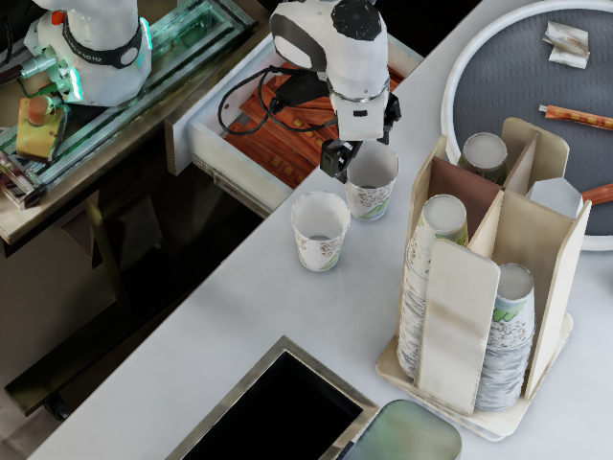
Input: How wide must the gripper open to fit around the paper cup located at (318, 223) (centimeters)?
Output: 8 cm
